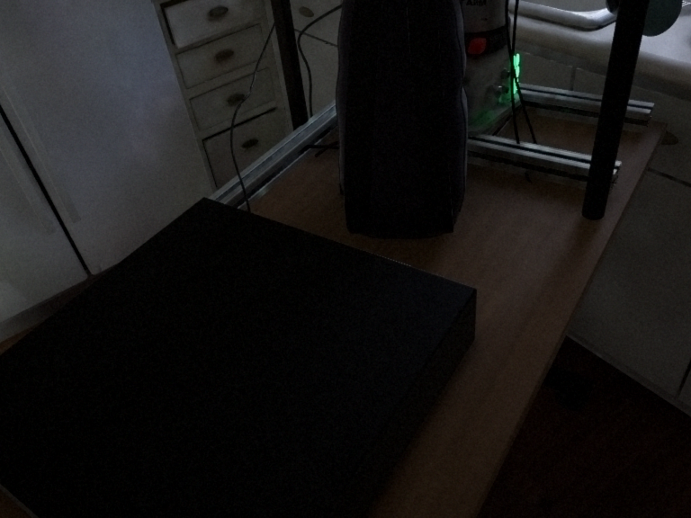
From this vantage point, how far off is the spot at pixel column 201, row 147? I need it in meters. Return JSON.
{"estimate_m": 2.3}
what is distance of the drawer located at column 228, row 55 to the camera
I need it in meters. Return JSON.
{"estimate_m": 2.1}
Is the spot at pixel column 655, row 174 farther from the camera than the spot at pixel column 20, row 153? Return JSON.
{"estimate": false}
Please tell me the depth of the spot at pixel column 551, row 58 as seen from the camera. I need it in meters. Return JSON.
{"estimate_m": 1.3}
How far does the spot at pixel column 67, row 369 lie from the point of view of this shot? I need it in meters. Return JSON.
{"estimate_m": 0.7}
How far away from the viewer does the spot at pixel column 645, row 229 sit? I need it in meters. Return JSON.
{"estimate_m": 1.3}
How far apart are the spot at pixel column 20, row 153 and the drawer located at column 228, row 55 in real space, point to point? I need it in meters. Return JSON.
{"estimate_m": 0.8}
does the spot at pixel column 471, row 335 sit further than 0.4 m away from the lens
Return JSON.
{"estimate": true}
